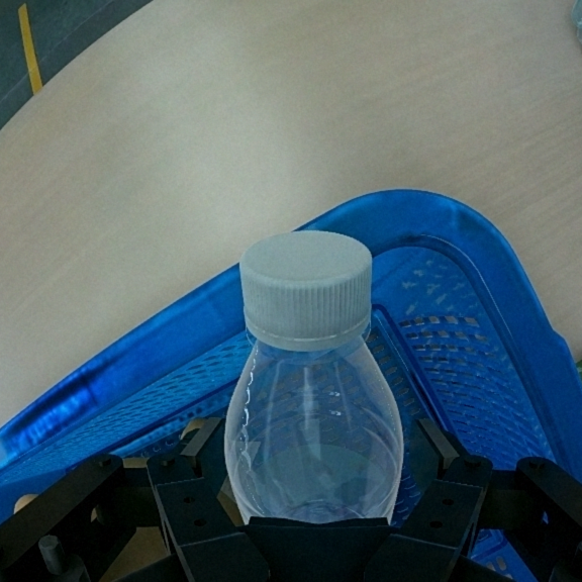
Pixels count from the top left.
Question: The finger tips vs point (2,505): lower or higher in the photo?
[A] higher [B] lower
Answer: A

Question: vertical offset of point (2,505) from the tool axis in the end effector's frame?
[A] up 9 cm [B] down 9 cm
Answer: B

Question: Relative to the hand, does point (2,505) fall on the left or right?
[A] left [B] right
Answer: A

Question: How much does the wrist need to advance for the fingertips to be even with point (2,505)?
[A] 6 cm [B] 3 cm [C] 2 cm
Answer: B

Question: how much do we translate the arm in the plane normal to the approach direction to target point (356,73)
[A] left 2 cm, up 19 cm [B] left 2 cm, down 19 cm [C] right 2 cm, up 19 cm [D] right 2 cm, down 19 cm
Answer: C

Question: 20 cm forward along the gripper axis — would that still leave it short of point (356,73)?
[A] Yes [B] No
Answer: B

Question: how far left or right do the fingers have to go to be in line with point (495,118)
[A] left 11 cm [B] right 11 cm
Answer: B

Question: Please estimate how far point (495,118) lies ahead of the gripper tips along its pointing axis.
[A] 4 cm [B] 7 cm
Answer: B

